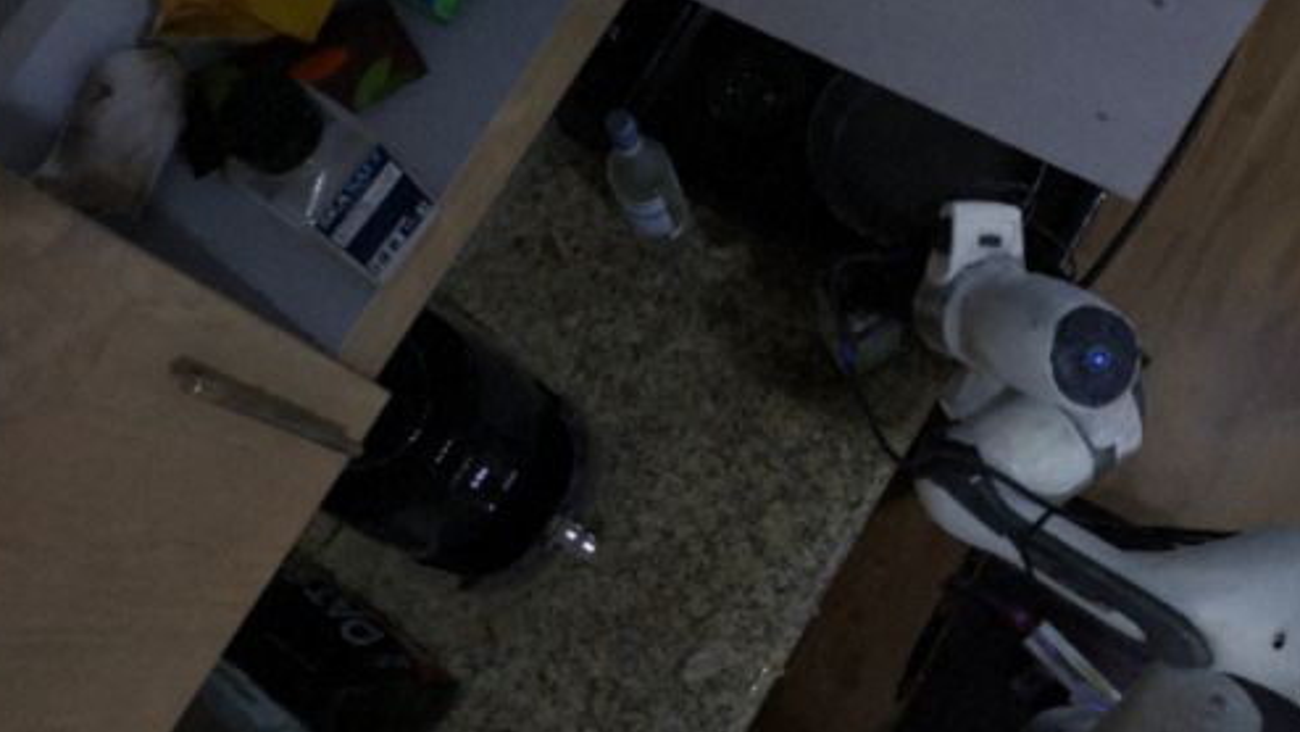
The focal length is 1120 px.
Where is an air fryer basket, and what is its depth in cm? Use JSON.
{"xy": [572, 538], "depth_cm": 120.0}
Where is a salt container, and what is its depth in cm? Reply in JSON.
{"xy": [388, 209], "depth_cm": 71.7}
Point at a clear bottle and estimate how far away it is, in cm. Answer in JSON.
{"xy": [661, 219], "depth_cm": 133.5}
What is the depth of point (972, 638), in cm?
136.0
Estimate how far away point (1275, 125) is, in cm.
227.4
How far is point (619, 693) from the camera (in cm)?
130.7
